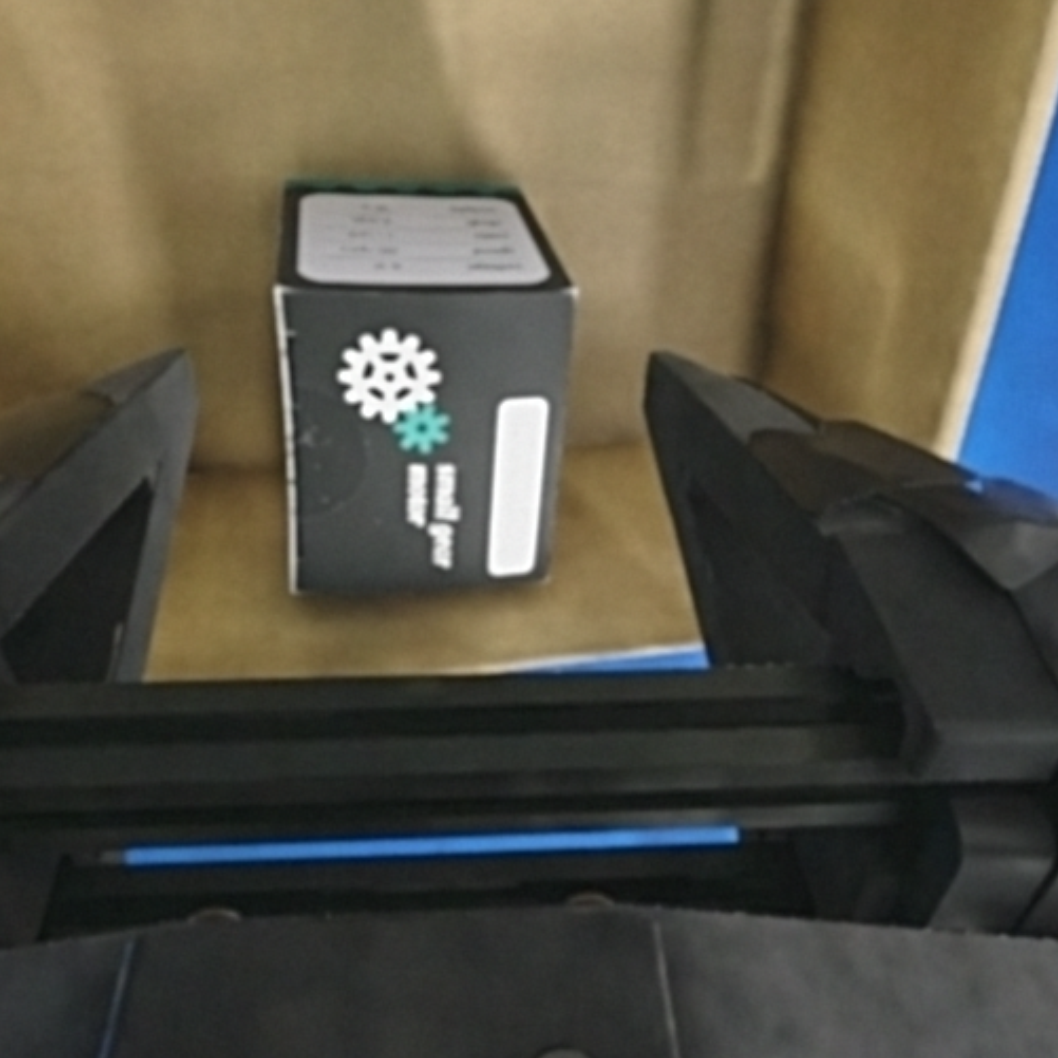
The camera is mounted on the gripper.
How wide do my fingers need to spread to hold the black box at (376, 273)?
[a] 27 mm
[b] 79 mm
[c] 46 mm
c
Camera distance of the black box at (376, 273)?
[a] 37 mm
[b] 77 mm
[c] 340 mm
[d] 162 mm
d
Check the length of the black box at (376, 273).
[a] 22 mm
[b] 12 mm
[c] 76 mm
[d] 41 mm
c
